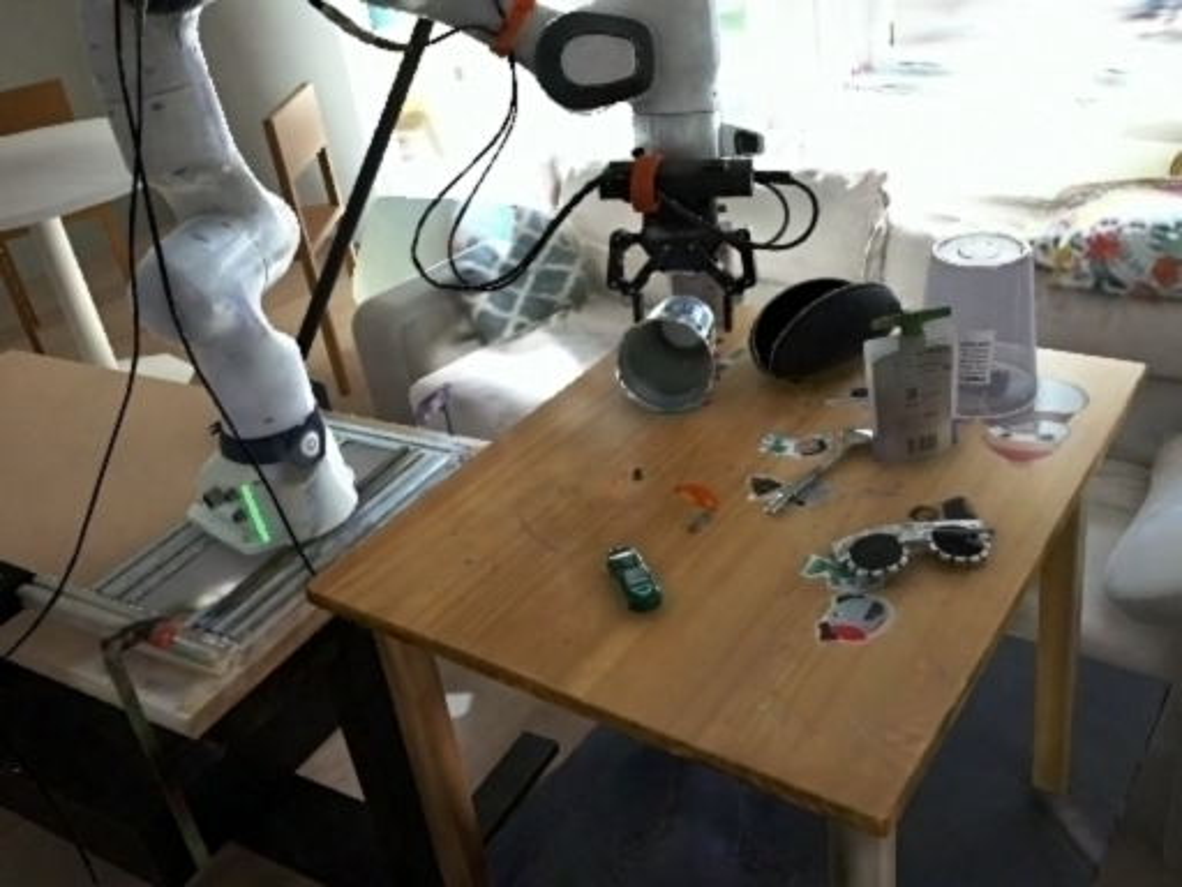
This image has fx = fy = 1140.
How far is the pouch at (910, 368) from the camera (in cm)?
98.6
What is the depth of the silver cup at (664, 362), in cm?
116.0
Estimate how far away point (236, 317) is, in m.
1.200
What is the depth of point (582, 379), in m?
1.186
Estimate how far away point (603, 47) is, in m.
1.042
